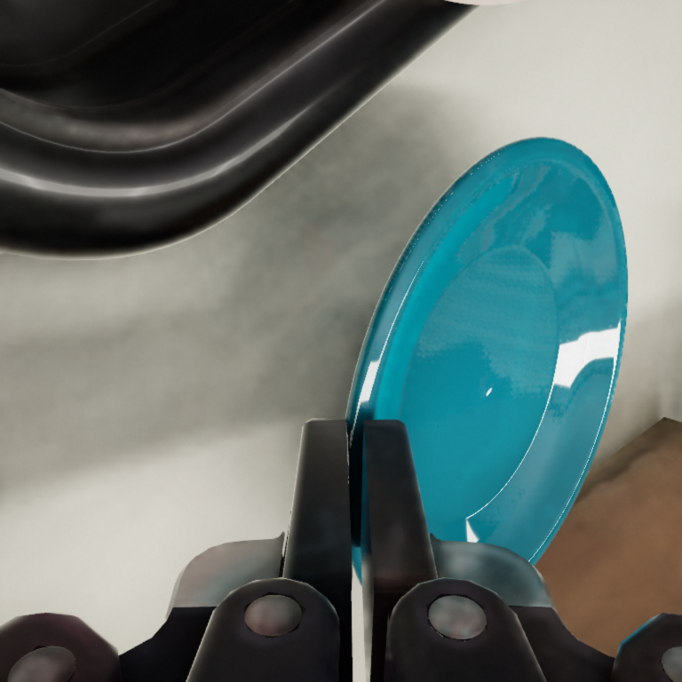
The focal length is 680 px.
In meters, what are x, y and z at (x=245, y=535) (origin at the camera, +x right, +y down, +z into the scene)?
(-0.019, 0.038, 0.133)

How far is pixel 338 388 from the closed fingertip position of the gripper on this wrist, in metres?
0.038

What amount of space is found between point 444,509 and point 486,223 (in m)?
0.058

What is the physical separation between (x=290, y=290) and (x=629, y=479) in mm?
174

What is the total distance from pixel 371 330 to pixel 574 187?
0.203 ft

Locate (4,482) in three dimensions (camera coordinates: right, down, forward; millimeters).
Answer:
(-48, 20, 96)

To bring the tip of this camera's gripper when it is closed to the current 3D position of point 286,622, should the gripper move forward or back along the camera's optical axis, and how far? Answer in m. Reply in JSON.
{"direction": "back", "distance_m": 0.047}

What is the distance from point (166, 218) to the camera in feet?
0.235

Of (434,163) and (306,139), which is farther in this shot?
(434,163)

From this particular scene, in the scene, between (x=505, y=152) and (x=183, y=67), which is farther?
(x=505, y=152)

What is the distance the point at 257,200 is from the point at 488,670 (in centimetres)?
8.4

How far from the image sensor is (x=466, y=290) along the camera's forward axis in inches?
4.97

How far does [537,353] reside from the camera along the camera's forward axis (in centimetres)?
15.2

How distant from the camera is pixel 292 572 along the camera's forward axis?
0.070m

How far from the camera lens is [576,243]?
0.147m

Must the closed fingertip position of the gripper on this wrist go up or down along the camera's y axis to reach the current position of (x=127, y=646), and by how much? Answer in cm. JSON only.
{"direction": "down", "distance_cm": 3.2}

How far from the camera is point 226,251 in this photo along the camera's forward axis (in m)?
0.114

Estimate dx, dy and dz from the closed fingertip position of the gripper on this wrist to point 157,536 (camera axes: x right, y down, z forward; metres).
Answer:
(-0.034, 0.013, 0.011)

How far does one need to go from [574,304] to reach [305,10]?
0.097m

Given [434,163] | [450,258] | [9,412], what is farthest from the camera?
[434,163]

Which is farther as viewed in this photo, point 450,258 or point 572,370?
point 572,370

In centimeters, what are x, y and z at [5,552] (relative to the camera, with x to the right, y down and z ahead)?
(-4.9, 3.1, 9.9)

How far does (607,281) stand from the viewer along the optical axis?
15.6cm

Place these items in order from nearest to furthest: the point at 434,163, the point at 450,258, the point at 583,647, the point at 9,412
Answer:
the point at 583,647 < the point at 9,412 < the point at 450,258 < the point at 434,163

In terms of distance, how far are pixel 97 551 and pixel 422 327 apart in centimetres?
6.5

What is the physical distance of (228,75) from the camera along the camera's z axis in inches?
3.01

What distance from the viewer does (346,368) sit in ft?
0.468
